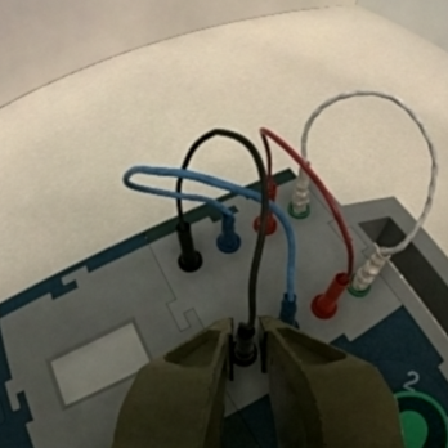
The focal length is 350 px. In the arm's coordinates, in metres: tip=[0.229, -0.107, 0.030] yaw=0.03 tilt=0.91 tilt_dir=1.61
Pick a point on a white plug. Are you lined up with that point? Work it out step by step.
White plug: pixel (371, 264)
Where the gripper would land if it went straight down: (245, 341)
Gap right in the picture ≈ 0.059 m
Gap up in the picture ≈ 0.032 m
Picture right, in the arm's axes = (cos(yaw), sin(yaw)) = (cos(0.03), sin(0.03)) = (1.000, 0.030)
Picture up, in the arm's axes = (-sin(yaw), cos(yaw)) = (-0.030, 1.000)
Move = gap right × picture right + gap up × picture up = 0.059 × (1.000, 0.030) + 0.032 × (-0.030, 1.000) = (0.058, 0.034) m
Goal = tip + move = (0.229, -0.107) + (0.058, 0.034) = (0.287, -0.073) m
Distance to move = √(0.058² + 0.034²) = 0.067 m
Lined up (within 0.02 m)? 0.067 ≥ 0.02, so no
